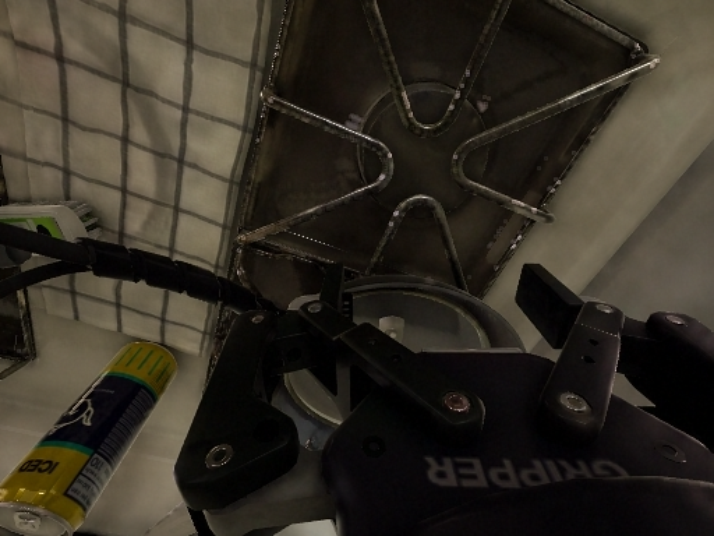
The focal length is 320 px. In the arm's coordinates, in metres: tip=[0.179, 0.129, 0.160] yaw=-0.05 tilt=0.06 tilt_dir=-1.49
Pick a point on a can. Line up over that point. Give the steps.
Can: at (134, 376)
Spot straight below the gripper: (404, 212)
Error right in the picture: about -0.231 m
Error up in the picture: about -0.135 m
Picture right, in the arm's axes = (cos(yaw), sin(yaw)) = (cos(-0.05), sin(-0.05)) = (0.999, -0.050)
Picture up, in the arm's axes = (-sin(yaw), cos(yaw)) = (0.050, 0.999)
Move = error right * picture right + error up * picture up = -0.231 * (0.999, -0.050) + (-0.135) * (0.050, 0.999) = (-0.238, -0.123) m
Target = tip + move = (0.179, 0.129) + (-0.238, -0.123) = (-0.059, 0.006) m
Length of the move = sqrt((-0.238)^2 + (-0.123)^2) = 0.268 m
Lined up before the move (within 0.02 m)? 0.268 >= 0.02, so no
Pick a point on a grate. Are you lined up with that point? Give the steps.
Grate: at (636, 59)
Spot straight below the gripper: (404, 212)
Error right in the picture: about 0.134 m
Error up in the picture: about 0.097 m
Picture right, in the arm's axes = (cos(yaw), sin(yaw)) = (cos(-0.05), sin(-0.05)) = (0.999, -0.050)
Picture up, in the arm's axes = (-sin(yaw), cos(yaw)) = (0.050, 0.999)
Move = error right * picture right + error up * picture up = 0.134 * (0.999, -0.050) + 0.097 * (0.050, 0.999) = (0.139, 0.090) m
Target = tip + move = (0.179, 0.129) + (0.139, 0.090) = (0.318, 0.219) m
Length of the move = sqrt(0.139^2 + 0.090^2) = 0.166 m
Lined up (within 0.02 m)? 0.166 >= 0.02, so no
